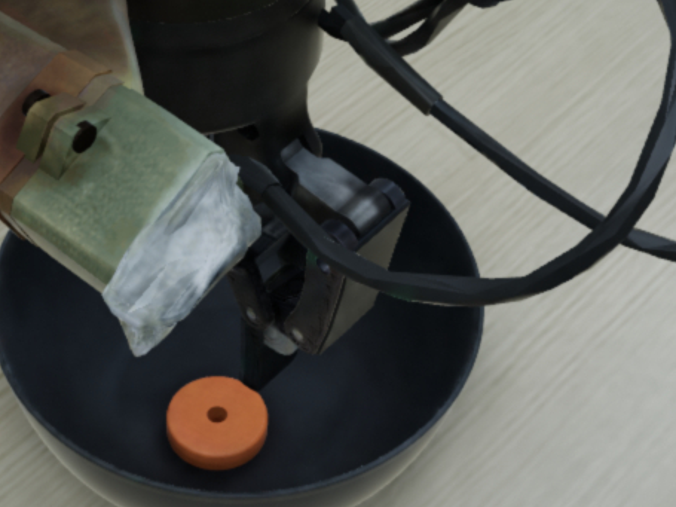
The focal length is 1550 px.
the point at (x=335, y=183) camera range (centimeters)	41.8
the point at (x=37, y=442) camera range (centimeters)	56.8
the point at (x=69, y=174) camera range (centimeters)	31.6
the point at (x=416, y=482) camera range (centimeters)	56.7
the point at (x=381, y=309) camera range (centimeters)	60.0
